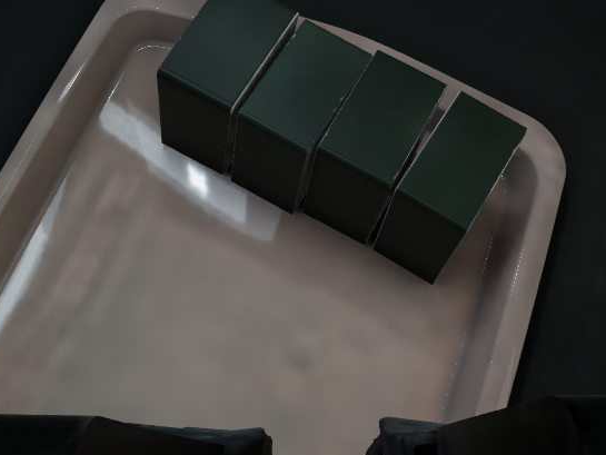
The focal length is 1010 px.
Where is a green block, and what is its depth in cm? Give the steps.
Position in the image: (343, 179)
Endpoints: (325, 224), (412, 66)
Span in pixels = √((412 - 325)² + (224 - 66)²) = 180 px
Physical span ≈ 5.1 cm
Depth = focal length · physical span / span in pixels = 1010 · 5.1 / 180 = 28.6 cm
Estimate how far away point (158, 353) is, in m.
0.27
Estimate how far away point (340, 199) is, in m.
0.28
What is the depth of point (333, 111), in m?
0.27
